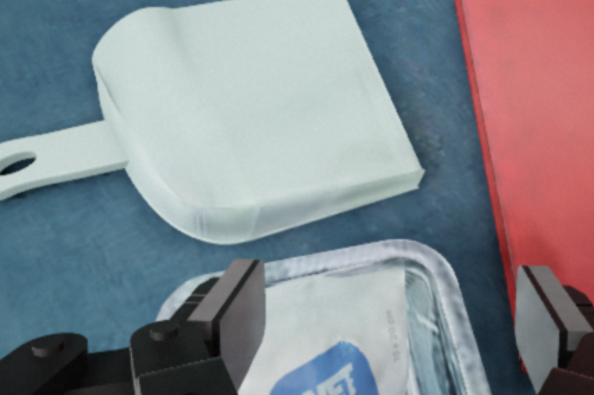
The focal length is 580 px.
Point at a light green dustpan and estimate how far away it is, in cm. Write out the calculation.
Pixel: (266, 160)
Edge pixels: (142, 8), (216, 243)
Apparent span = √((216 − 142)² + (243 − 8)²) = 246 px
Real span ≈ 12.3 cm
Distance from the camera = focal length × real span / apparent span = 580 × 12.3 / 246 = 29.0 cm
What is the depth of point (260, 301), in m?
0.147
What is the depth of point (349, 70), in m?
0.304
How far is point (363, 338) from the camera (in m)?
0.223
